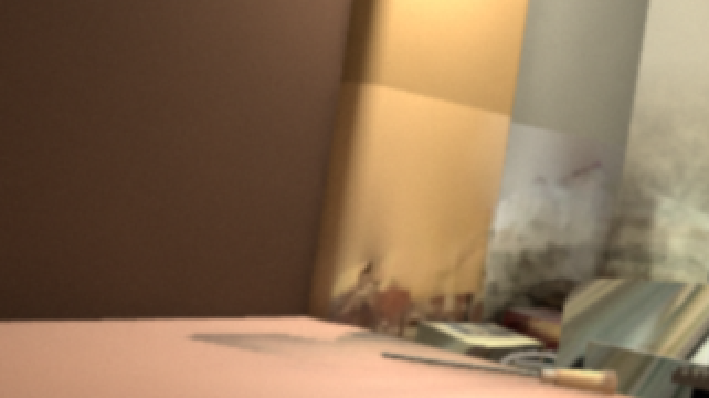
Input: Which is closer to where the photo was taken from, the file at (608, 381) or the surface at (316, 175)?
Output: file at (608, 381)
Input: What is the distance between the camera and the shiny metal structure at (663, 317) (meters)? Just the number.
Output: 2.02
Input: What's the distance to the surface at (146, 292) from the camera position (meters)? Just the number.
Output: 1.89
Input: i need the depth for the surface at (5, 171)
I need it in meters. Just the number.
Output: 1.61
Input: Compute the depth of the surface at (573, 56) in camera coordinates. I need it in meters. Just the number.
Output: 2.87
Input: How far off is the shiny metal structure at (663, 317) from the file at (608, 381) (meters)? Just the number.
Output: 0.25
